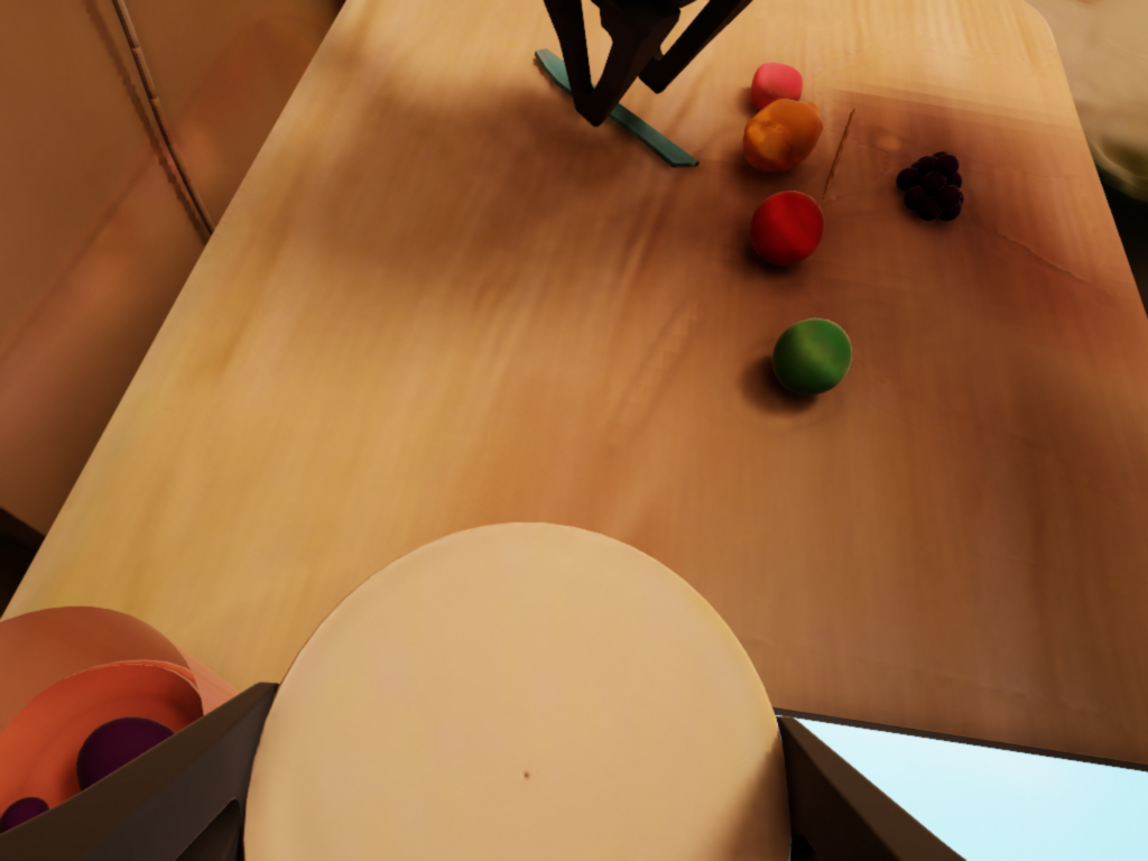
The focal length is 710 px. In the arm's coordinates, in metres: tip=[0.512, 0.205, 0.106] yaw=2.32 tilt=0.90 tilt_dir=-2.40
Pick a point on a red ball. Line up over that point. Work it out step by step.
Red ball: at (799, 232)
Where the gripper would land: (517, 782)
Error right in the image ~ 0.095 m
Error up in the image ~ 0.202 m
Image right, in the arm's axes = (cos(yaw), sin(yaw)) = (cos(2.32), sin(2.32)) = (-0.681, 0.732)
Image up, in the arm's axes = (-sin(yaw), cos(yaw)) = (-0.732, -0.681)
Move = error right * image right + error up * image up = 0.095 * (-0.681, 0.732) + 0.202 * (-0.732, -0.681) = (-0.213, -0.068) m
Goal = tip + move = (0.512, 0.205) + (-0.213, -0.068) = (0.299, 0.137) m
Distance to move = sqrt((-0.213)**2 + (-0.068)**2) = 0.224 m
Lined up to begin with (within 0.02 m)? 0.224 >= 0.02, so no
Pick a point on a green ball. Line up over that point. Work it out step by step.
Green ball: at (809, 354)
Where the gripper would land: (517, 782)
Error right in the image ~ 0.091 m
Error up in the image ~ 0.141 m
Image right, in the arm's axes = (cos(yaw), sin(yaw)) = (cos(2.32), sin(2.32)) = (-0.681, 0.732)
Image up, in the arm's axes = (-sin(yaw), cos(yaw)) = (-0.732, -0.681)
Move = error right * image right + error up * image up = 0.091 * (-0.681, 0.732) + 0.141 * (-0.732, -0.681) = (-0.165, -0.029) m
Goal = tip + move = (0.512, 0.205) + (-0.165, -0.029) = (0.347, 0.176) m
Distance to move = sqrt((-0.165)**2 + (-0.029)**2) = 0.168 m
Lined up to begin with (within 0.02 m)? 0.168 >= 0.02, so no
